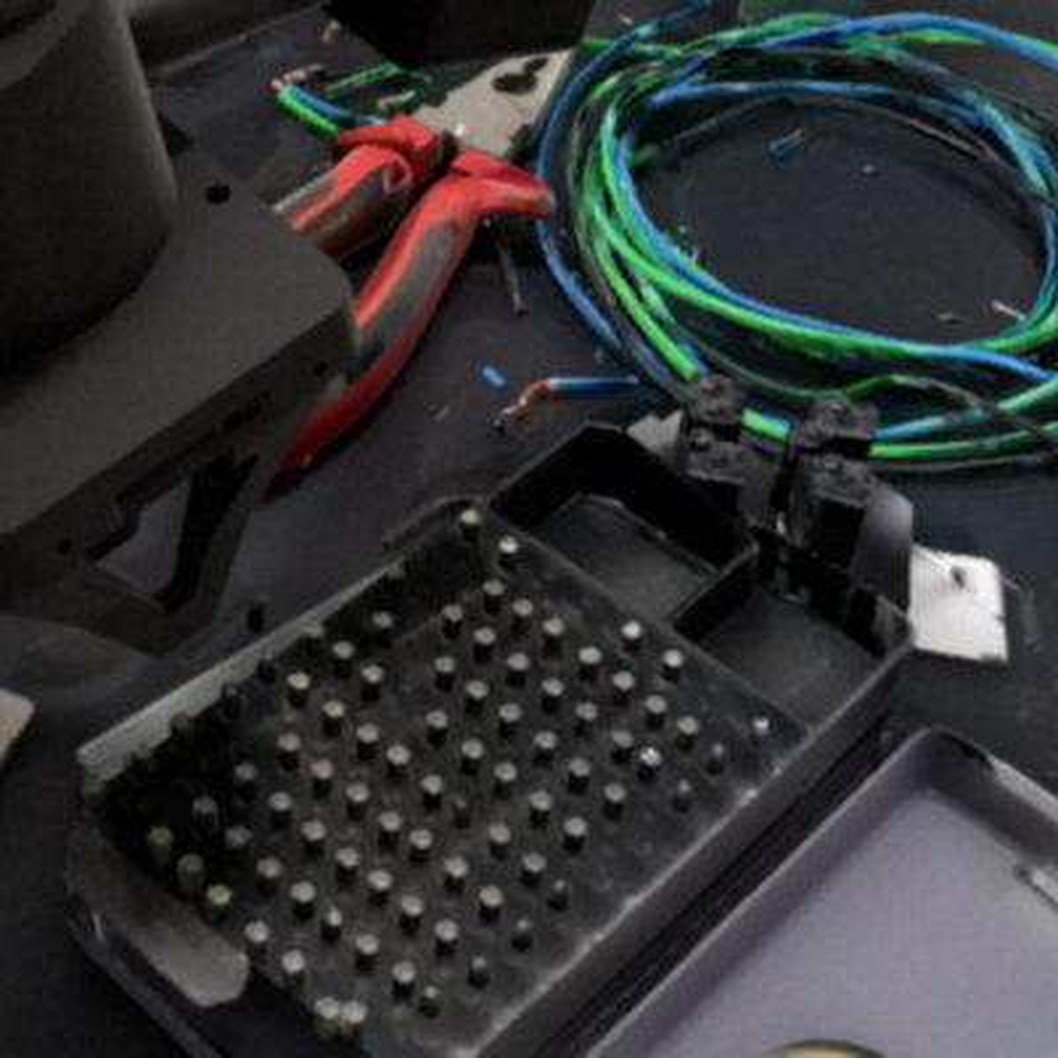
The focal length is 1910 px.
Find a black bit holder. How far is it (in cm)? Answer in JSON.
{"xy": [374, 850], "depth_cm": 34.5}
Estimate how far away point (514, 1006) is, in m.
0.324
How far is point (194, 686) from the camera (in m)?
0.408
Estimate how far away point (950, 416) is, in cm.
47.9
